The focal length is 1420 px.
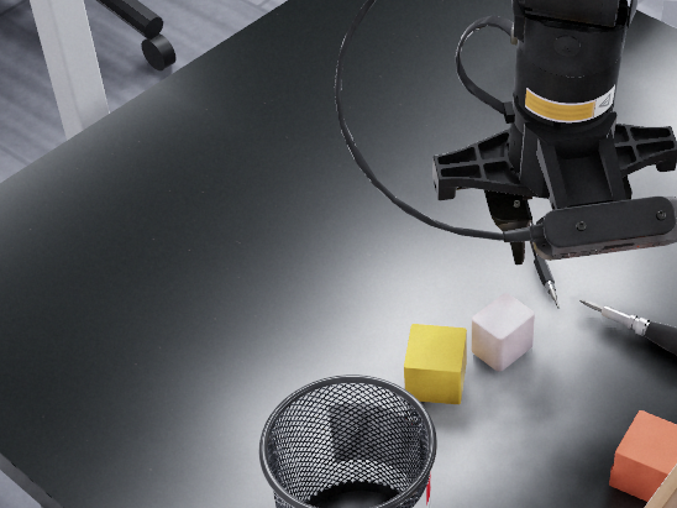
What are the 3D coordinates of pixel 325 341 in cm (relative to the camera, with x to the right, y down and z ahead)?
(-0.8, 5.5, 89.7)

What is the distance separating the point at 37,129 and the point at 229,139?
125.9 cm

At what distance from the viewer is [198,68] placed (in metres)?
1.099

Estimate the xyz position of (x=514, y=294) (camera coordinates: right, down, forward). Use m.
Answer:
(0.114, 0.026, 0.914)

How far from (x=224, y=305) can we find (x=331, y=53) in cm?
26.8

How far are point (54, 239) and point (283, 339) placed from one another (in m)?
0.186

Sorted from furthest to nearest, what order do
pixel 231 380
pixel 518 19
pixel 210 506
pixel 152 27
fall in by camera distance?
pixel 152 27, pixel 231 380, pixel 210 506, pixel 518 19

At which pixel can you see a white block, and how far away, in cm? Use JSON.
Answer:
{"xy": [492, 330], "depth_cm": 85.3}

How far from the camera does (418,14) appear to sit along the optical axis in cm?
113.2

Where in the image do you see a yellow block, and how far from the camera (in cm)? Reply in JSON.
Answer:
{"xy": [433, 347], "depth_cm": 84.7}

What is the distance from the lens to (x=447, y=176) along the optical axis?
2.714 feet

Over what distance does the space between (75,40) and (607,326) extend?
1.163m

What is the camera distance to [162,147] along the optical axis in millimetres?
1037

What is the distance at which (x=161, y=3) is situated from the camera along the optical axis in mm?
2449

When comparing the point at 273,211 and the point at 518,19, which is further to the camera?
the point at 273,211

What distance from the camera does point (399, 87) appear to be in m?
1.069

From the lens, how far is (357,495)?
2.661 ft

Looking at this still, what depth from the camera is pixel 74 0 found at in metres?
1.849

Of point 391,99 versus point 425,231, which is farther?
point 391,99
